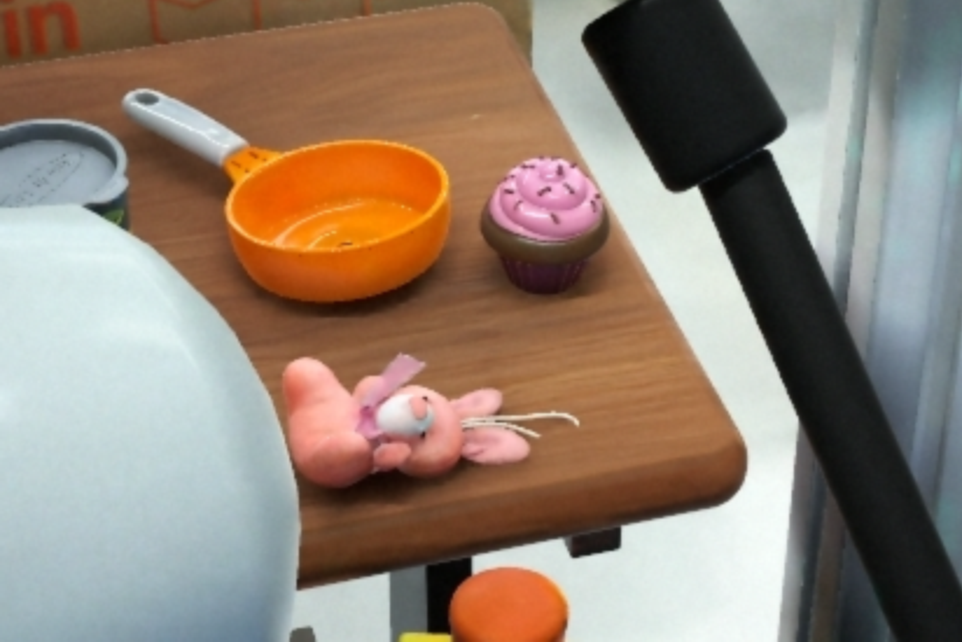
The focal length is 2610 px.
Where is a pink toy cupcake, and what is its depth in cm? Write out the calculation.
Location: (528, 211)
Edges: (512, 168), (578, 277)
Span in pixels = √((578 − 512)² + (277 − 168)²) = 127 px
True span ≈ 5.1 cm
Depth = focal length × true span / span in pixels = 2610 × 5.1 / 127 = 104.8 cm
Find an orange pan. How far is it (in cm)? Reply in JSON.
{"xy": [316, 194], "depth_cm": 108.2}
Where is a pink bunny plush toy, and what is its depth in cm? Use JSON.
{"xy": [430, 433], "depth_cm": 93.0}
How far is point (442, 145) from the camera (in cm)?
112.5
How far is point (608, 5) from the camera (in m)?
2.704
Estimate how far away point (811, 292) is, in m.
0.462
